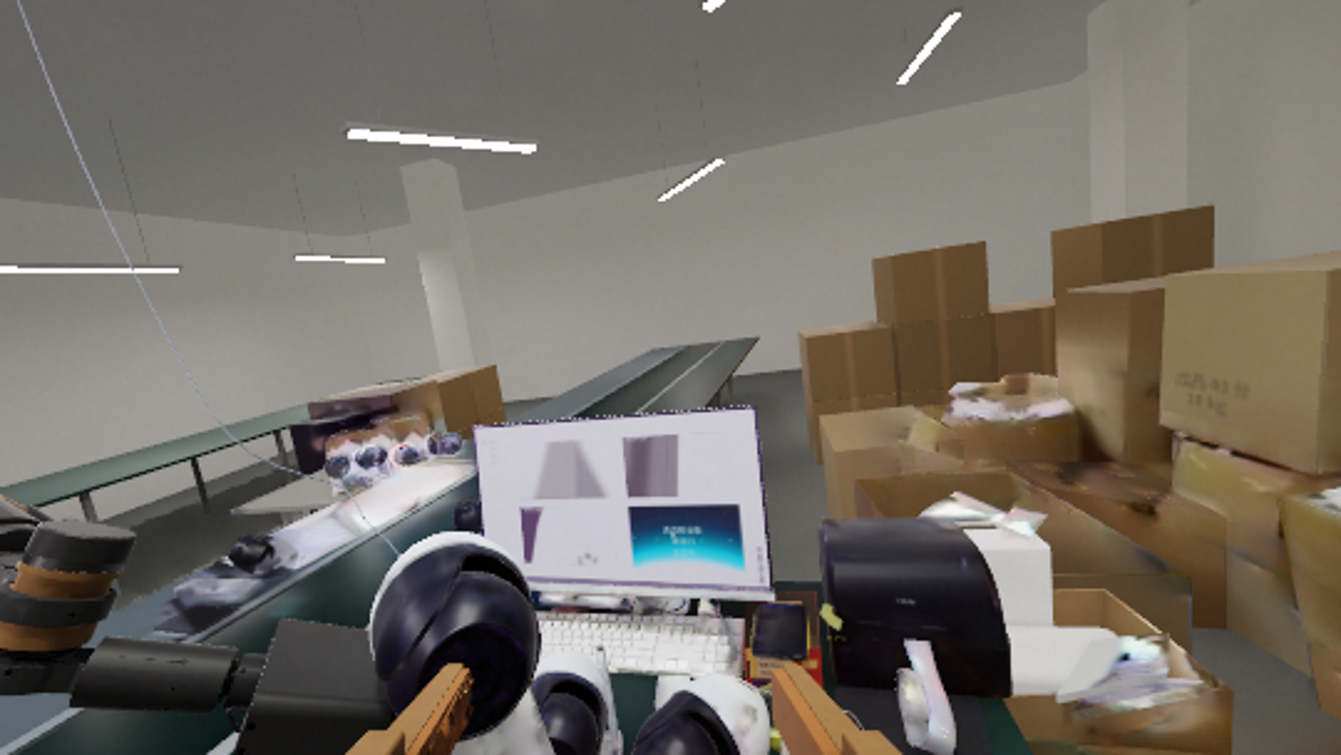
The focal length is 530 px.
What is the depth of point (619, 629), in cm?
99.7
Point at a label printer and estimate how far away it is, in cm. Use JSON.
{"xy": [902, 577], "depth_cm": 76.9}
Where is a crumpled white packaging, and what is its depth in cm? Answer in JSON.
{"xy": [1133, 664], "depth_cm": 90.9}
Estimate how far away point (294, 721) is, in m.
0.341
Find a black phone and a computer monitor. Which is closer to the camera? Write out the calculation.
Black phone: pixel (773, 637), depth ≈ 83.5 cm
Computer monitor: pixel (632, 483), depth ≈ 94.2 cm
Comparison: 83.5 < 94.2
Closer to the camera: black phone
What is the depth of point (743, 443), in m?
0.876
